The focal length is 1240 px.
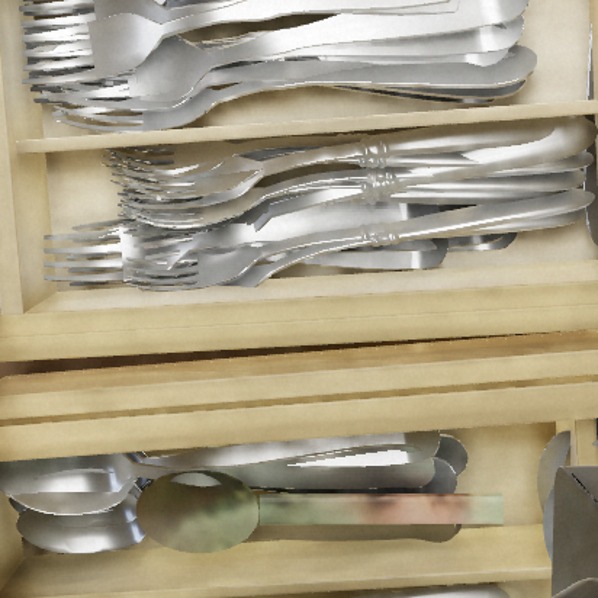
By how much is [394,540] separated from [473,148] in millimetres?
166

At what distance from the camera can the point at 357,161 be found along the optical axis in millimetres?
481

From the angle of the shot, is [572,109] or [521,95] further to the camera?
[521,95]

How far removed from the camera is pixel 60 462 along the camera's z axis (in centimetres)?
50.4

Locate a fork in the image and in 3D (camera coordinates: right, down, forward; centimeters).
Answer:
(462,31), at (6.4, -10.5, 48.4)

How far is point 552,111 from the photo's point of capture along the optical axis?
45.0 cm

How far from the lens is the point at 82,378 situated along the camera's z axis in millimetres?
485

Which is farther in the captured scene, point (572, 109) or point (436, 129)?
point (436, 129)

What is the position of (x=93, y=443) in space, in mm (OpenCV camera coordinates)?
(-78, 54, 467)

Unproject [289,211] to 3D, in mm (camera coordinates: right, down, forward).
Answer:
(-4, -35, 491)

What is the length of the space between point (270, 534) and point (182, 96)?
181 mm

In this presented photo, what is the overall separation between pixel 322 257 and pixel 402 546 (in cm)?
12.2

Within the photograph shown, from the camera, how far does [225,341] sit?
0.46 m

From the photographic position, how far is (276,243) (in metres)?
0.49

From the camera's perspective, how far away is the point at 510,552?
1.625ft

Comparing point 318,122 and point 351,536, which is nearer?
point 318,122

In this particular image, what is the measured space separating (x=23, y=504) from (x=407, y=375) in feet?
0.54

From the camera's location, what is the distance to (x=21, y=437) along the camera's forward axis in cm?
46.8
